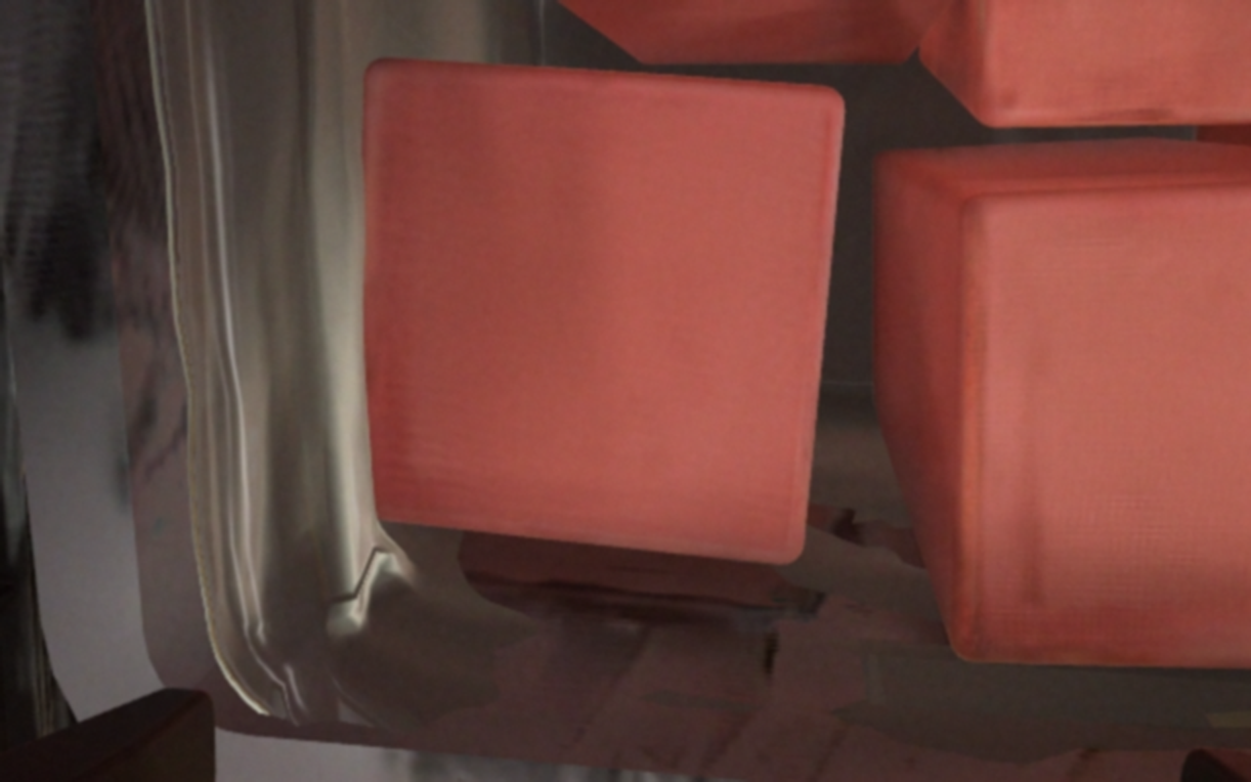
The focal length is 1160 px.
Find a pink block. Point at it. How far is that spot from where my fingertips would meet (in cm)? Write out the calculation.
Where the fingertips would meet: pixel (693, 775), depth: about 10.4 cm
Pink block: pixel (511, 296), depth: about 21.6 cm
Forward = object depth - fingertip depth = 21.6 - 10.4 = 11.2 cm
Right of the fingertips: about -2.7 cm
Down from the fingertips: about -5.2 cm
Total distance = sqrt(forward^2 + right^2 + down^2) = sqrt(11.2^2 + (-2.7)^2 + (-5.2)^2) = 12.6 cm
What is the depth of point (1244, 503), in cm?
20.4
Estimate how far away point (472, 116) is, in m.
0.211
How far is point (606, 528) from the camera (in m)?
0.221
